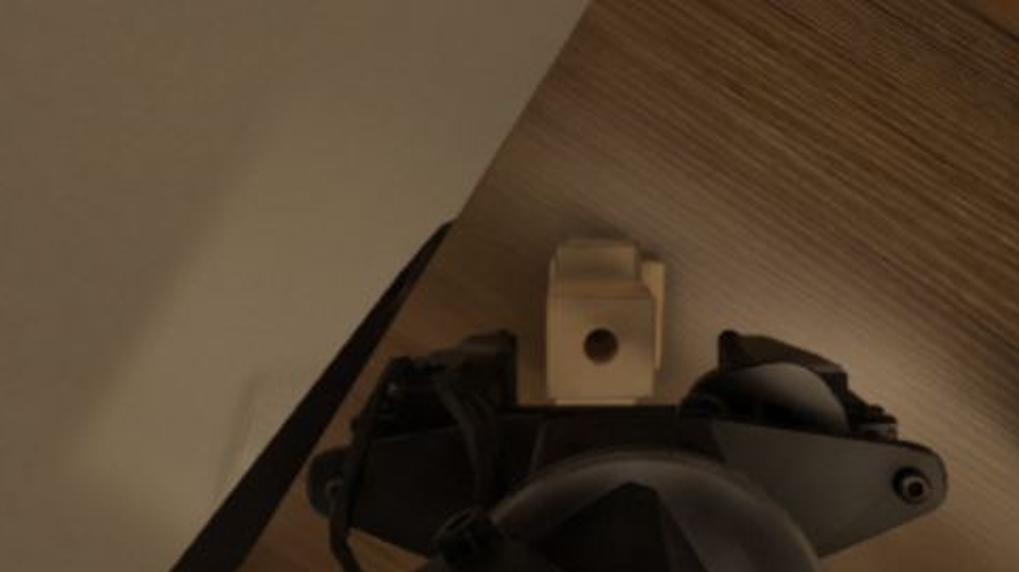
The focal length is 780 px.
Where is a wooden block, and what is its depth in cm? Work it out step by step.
Pixel: (621, 312)
Endpoints: (601, 282), (601, 397)
Apparent size = 397 - 282 = 115 px
Physical size ≈ 3.5 cm
Depth = focal length · physical size / apparent size = 780 · 3.5 / 115 = 23.7 cm
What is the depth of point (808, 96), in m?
0.315
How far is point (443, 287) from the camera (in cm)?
31.6
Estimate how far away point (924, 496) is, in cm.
12.2
